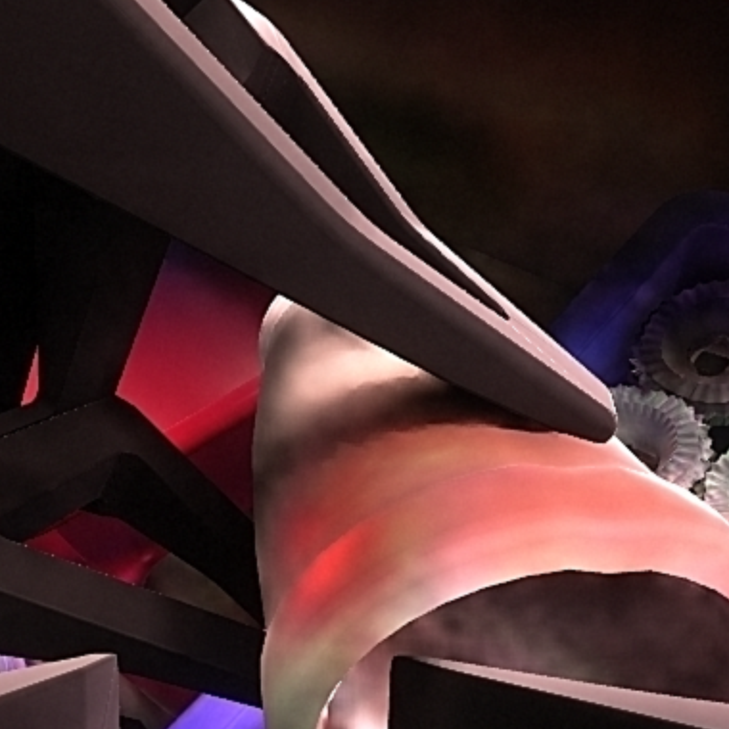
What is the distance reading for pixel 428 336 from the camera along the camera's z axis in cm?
6.4

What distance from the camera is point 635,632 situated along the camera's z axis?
0.079 metres

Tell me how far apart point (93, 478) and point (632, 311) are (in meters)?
0.304

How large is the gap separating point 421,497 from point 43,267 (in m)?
0.084

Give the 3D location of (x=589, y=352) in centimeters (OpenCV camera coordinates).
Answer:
(10.0, -0.2, 33.8)

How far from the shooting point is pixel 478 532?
0.052 meters

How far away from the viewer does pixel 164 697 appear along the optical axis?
639 mm

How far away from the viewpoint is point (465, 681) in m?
0.047

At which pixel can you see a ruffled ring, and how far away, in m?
(724,315), 0.365 m

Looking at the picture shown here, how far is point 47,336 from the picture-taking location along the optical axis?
0.358ft

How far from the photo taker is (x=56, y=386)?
111 mm

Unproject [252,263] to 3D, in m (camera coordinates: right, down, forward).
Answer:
(-0.011, -0.009, 0.060)

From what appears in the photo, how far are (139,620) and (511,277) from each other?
1000 mm

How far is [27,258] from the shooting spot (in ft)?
0.382
